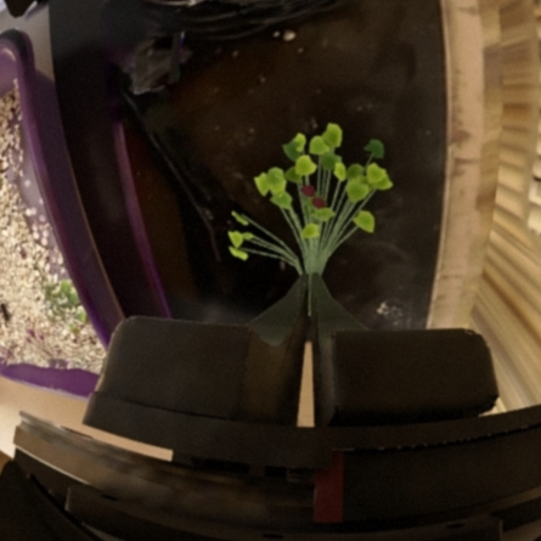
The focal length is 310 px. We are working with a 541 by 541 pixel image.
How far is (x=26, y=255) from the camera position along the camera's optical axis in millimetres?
171

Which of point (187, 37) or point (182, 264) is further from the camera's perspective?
point (182, 264)

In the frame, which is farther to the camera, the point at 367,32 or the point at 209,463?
the point at 367,32

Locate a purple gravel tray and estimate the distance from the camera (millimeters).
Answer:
(71, 234), 127 millimeters

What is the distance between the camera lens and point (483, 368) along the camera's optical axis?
0.029 metres

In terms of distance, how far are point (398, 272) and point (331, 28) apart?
0.118m

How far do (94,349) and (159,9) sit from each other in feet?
0.688

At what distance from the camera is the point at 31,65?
0.088 m

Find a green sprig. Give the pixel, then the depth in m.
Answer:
(311,208), 0.133 m

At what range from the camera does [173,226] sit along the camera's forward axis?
0.152 m

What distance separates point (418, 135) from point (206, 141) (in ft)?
0.307

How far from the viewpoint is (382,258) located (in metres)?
0.144

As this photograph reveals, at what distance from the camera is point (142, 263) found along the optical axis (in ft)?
0.543

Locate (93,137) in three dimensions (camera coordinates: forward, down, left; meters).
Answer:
(0.135, -0.066, 0.094)

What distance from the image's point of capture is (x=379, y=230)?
0.138 meters

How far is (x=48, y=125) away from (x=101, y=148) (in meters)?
0.034

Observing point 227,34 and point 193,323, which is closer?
point 193,323

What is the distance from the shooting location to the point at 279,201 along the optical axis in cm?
12.9

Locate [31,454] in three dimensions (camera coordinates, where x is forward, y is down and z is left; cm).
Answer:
(3.3, 2.8, 3.8)
